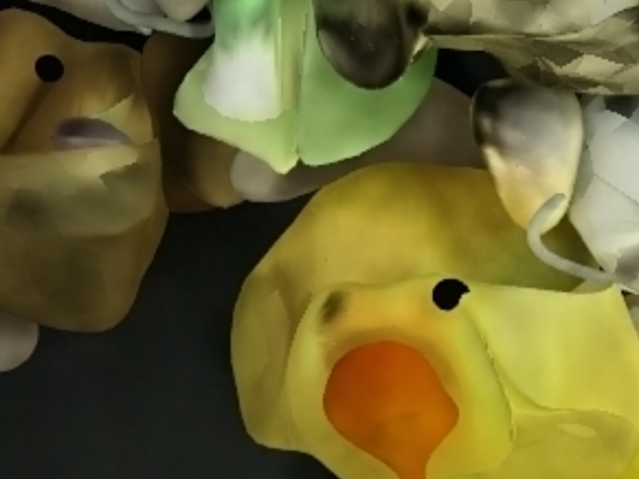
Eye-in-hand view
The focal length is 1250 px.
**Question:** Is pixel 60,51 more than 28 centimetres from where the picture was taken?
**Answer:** no

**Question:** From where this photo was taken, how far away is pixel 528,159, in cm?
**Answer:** Its depth is about 13.9 centimetres.

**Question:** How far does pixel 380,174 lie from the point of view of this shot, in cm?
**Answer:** About 15.2 centimetres.

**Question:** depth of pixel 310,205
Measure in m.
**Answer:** The depth is 0.156 metres.

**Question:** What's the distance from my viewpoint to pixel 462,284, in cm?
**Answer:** Estimated at 13.1 centimetres.

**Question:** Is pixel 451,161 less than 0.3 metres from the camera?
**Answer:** yes

